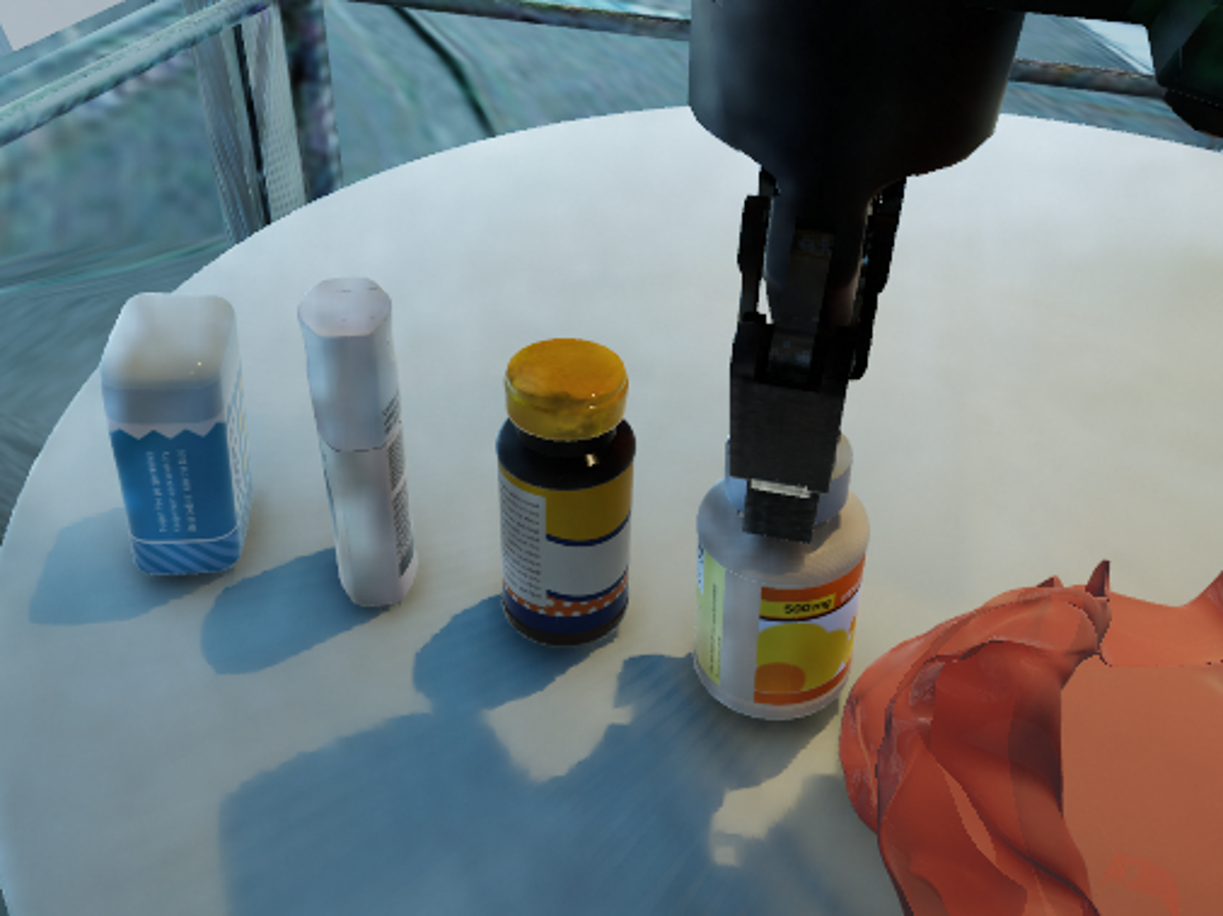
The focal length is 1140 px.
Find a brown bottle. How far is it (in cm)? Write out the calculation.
Pixel: (549, 598)
Edge pixels: (500, 532), (630, 532)
Span in pixels = 630 - 500 = 130 px
Physical span ≈ 4.5 cm
Depth = focal length · physical span / span in pixels = 1140 · 4.5 / 130 = 39.5 cm
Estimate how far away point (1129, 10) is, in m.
0.22
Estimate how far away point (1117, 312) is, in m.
0.65
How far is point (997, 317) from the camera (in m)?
0.64
